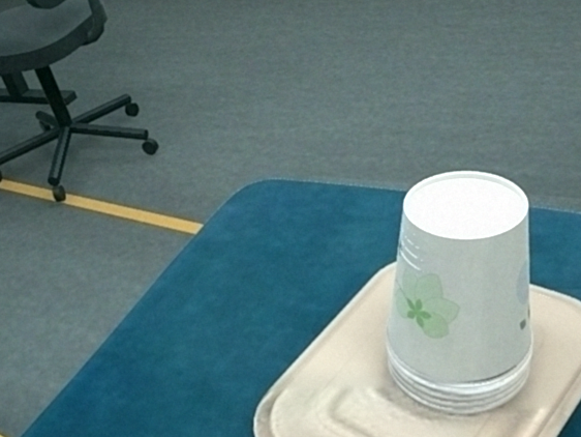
Tell me the actual length of the paper cup at pixel <432, 312>. Use inches. Digits only. -> 3.9
I'd like to know the distance between the white cup at pixel <441, 409> and the paper cup at pixel <432, 312>. Use inches. Digits only. -> 2.3
Is the paper cup at pixel <432, 312> more than 5 in wide, edge to edge? Return a boolean. -> false
